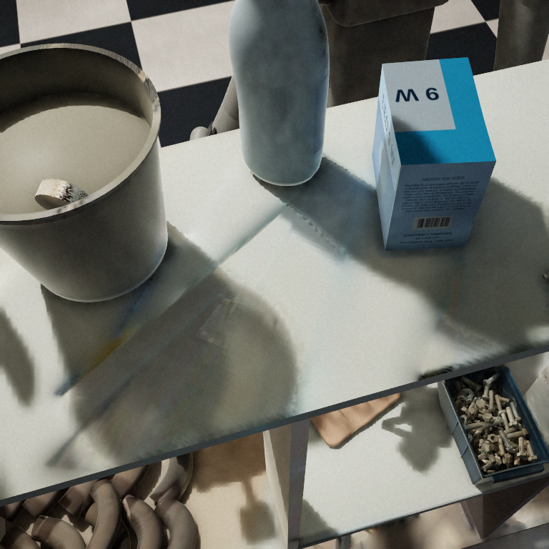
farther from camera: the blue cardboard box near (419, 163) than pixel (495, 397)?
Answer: No
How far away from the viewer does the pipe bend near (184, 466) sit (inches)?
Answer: 39.4 inches
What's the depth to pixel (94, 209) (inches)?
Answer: 16.4 inches
